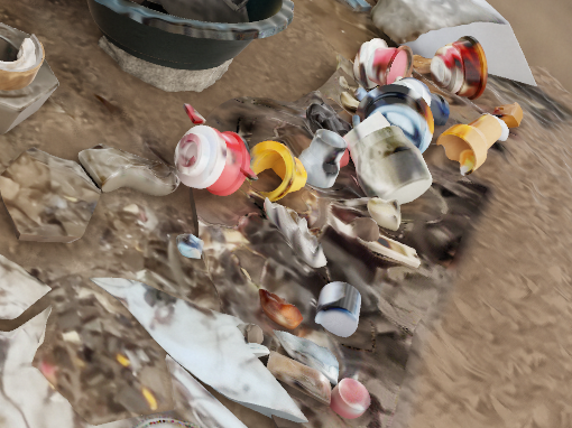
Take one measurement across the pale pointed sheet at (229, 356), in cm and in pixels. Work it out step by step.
Real size ≈ 24.8 cm
Edge pixels: (133, 280), (308, 420)
Size in the image = sqrt((308 - 133)^2 + (420 - 280)^2) = 224 px
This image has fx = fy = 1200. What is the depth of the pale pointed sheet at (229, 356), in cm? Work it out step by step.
Depth = focal length * real size / size in the image = 1200 * 24.8 / 224 = 132.9 cm
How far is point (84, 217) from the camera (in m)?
1.335
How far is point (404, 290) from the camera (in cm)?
148.0
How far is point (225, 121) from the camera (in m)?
1.642
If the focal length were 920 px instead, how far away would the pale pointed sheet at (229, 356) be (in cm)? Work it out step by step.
Depth = focal length * real size / size in the image = 920 * 24.8 / 224 = 101.9 cm
